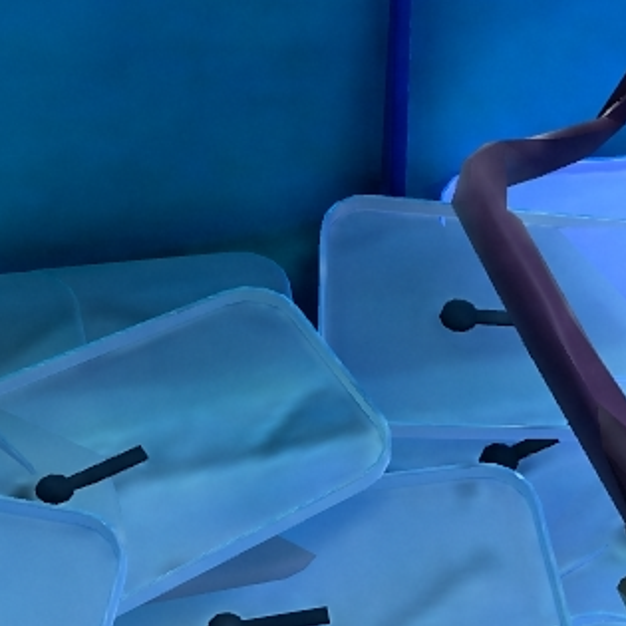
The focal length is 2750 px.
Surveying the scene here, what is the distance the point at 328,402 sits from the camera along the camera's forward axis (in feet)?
1.47

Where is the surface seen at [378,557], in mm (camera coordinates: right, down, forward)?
(10, 38, 431)

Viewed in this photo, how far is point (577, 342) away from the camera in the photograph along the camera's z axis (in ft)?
0.85

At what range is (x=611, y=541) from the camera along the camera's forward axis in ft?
1.44

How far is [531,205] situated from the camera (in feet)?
1.60

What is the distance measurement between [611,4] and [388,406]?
79 mm

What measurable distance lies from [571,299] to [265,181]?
5.7cm

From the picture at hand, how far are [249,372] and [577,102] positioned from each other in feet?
0.27

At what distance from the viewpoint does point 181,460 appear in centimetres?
43.9

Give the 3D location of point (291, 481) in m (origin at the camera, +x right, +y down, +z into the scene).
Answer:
(-0.003, 0.027, 0.436)

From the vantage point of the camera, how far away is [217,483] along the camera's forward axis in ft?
1.43

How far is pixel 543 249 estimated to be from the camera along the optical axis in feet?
1.58

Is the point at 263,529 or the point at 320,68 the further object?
the point at 320,68

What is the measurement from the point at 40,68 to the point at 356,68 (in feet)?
0.18

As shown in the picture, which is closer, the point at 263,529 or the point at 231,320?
the point at 263,529

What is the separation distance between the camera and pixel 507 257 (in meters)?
0.27

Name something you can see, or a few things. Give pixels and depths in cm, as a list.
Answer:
- translucent rounded plate (271, 424): 44.4 cm
